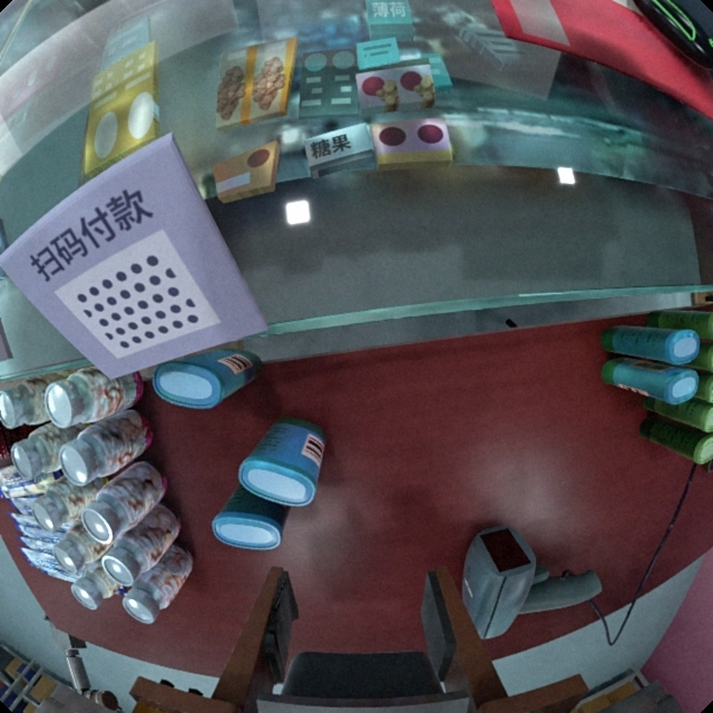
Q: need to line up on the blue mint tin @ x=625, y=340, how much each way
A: right 0.198 m and up 0.089 m
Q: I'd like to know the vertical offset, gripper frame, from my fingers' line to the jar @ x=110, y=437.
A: up 0.026 m
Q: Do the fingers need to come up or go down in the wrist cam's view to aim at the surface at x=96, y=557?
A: down
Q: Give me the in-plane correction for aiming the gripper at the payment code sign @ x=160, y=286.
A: left 0.071 m and up 0.113 m
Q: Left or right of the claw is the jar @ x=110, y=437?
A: left
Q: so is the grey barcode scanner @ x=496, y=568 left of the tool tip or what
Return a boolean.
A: false
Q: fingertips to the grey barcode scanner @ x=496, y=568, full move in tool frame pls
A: right 0.097 m, down 0.070 m and forward 0.080 m
